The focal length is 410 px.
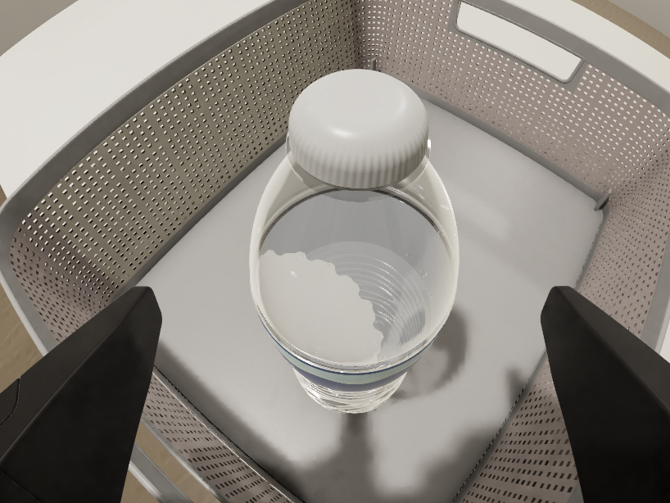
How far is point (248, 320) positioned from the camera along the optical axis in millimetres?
265

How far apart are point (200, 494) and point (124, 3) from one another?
3.563 ft

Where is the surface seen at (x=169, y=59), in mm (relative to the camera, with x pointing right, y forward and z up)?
(-194, 417, 224)

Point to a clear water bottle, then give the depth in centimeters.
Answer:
(319, 279), 8.6 centimeters

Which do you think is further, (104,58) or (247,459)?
(104,58)

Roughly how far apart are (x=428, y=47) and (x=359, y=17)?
0.066 m

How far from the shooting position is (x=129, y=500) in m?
0.873

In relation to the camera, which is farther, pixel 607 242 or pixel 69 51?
pixel 69 51

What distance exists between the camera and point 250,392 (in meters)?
0.242

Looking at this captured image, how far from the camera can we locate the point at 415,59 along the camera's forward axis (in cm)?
33.6

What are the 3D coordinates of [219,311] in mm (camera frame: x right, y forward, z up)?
(-78, 269, -40)

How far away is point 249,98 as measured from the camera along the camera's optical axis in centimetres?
27.9

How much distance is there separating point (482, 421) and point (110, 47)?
0.584 metres

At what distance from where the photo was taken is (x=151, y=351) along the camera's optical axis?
0.081m

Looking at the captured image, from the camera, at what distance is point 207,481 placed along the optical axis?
14.8 cm

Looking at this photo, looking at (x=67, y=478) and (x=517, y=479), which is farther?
(x=517, y=479)

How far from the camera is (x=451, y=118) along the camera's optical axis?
349mm

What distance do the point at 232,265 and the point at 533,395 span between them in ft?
0.715
